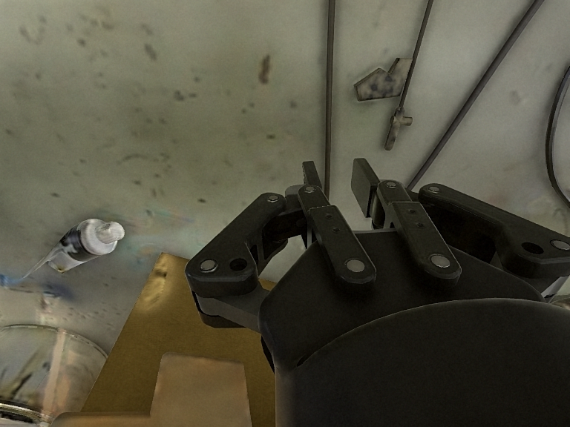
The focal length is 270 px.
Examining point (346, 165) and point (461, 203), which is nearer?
point (461, 203)

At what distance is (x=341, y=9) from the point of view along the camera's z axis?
172 mm

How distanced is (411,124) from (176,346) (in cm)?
25.5

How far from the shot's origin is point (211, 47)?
18.1cm

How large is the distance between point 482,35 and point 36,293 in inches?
19.05

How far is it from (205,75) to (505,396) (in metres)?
0.215

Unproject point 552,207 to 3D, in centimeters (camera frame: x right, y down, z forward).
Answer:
(26.7, -0.6, 26.6)

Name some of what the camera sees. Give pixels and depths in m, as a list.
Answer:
- small white container [70,250]: 0.234 m
- long thin rod [327,138]: 0.212 m
- black cord [558,101]: 0.203 m

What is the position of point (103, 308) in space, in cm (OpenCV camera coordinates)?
(-21.8, 11.4, 32.1)

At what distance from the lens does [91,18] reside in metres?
0.169

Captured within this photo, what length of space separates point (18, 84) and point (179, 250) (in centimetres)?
17.5

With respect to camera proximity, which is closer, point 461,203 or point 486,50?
point 461,203

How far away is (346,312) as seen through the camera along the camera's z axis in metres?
0.073

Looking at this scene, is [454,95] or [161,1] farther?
[454,95]

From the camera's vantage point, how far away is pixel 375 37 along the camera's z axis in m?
0.181

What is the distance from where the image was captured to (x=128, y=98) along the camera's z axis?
19.6 centimetres

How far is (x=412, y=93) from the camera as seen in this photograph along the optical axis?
0.202 metres

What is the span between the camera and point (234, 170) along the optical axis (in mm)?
230
